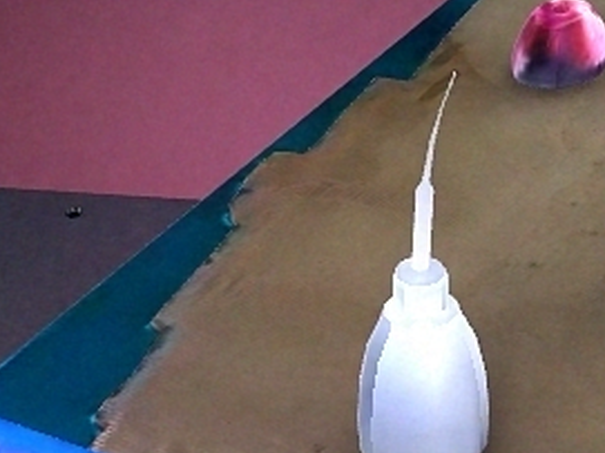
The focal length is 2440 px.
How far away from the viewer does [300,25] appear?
227.8 centimetres

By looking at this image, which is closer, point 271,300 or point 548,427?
point 548,427

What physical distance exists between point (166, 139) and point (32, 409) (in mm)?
1417

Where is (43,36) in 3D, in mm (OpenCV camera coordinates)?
(-243, -178, 2282)

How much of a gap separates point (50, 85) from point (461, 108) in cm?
140.6

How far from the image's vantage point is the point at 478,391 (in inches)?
26.46

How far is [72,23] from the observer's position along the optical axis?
90.54 inches

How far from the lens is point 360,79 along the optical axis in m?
0.862

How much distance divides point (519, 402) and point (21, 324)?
58.9cm

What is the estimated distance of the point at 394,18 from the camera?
228.0 centimetres

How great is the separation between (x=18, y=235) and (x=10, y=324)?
0.079 meters

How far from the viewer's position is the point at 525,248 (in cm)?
77.1

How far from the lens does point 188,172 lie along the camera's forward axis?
209.0 centimetres

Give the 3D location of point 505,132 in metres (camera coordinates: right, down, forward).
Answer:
(0.069, -0.032, 0.825)

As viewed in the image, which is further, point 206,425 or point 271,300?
point 271,300

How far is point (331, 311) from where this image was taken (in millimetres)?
750
